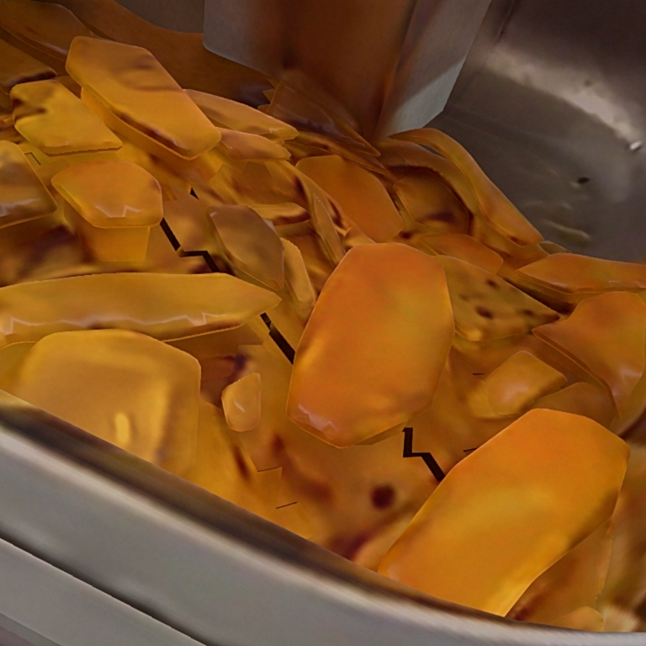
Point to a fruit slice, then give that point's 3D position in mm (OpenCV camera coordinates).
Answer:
(572, 484), at (69, 44, 250)

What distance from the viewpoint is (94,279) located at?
0.219 metres

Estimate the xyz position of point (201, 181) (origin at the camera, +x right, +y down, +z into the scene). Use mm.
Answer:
(-35, -40, 257)

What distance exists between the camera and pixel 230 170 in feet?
0.929

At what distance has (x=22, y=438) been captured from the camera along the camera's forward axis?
0.119 metres

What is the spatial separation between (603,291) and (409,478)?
0.567ft

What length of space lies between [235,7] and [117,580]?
0.338 meters

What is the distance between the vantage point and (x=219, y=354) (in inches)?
9.03

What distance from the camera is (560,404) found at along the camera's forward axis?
1.033 ft

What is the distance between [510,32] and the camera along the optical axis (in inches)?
19.74

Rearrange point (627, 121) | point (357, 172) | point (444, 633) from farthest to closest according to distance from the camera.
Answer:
point (627, 121) → point (357, 172) → point (444, 633)

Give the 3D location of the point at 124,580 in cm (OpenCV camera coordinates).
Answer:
(-2.4, 3.0, 10.7)

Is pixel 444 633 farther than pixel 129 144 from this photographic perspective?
No

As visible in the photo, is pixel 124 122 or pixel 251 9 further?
pixel 251 9

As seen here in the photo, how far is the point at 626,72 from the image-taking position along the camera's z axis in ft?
1.571

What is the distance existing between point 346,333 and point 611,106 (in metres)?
0.308

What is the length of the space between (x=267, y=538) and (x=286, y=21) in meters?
0.316

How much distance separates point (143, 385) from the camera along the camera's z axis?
18.8 centimetres
